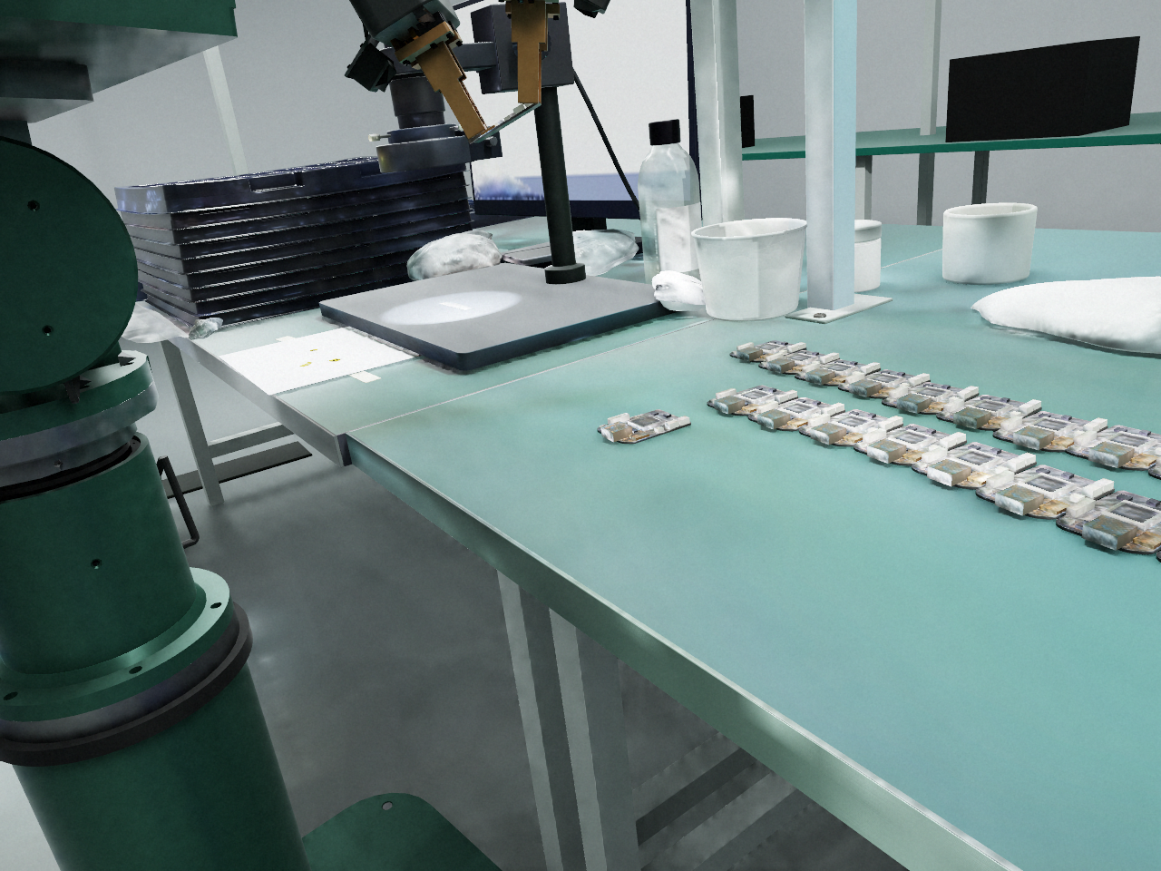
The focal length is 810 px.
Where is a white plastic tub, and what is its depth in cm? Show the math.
Position in the image: (769, 254)
Edges: (700, 274), (802, 264)
Apparent size = √((802 − 700)² + (274 − 264)²) = 102 px
Physical size ≈ 9.4 cm
Distance from the camera = focal length × physical size ÷ apparent size = 810 × 9.4 ÷ 102 = 74.6 cm
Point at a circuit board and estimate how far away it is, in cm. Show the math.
Position in the image: (661, 423)
Edges: (597, 431), (689, 421)
Apparent size = √((689 − 597)² + (431 − 421)²) = 93 px
Physical size ≈ 6.0 cm
Distance from the camera = focal length × physical size ÷ apparent size = 810 × 6.0 ÷ 93 = 52.3 cm
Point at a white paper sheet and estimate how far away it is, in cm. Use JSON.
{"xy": [338, 355], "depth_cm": 80.6}
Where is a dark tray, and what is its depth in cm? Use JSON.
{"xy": [152, 202], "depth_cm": 99.6}
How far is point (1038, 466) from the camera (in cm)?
41.7
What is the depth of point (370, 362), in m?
0.765
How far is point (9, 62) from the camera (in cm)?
34.5
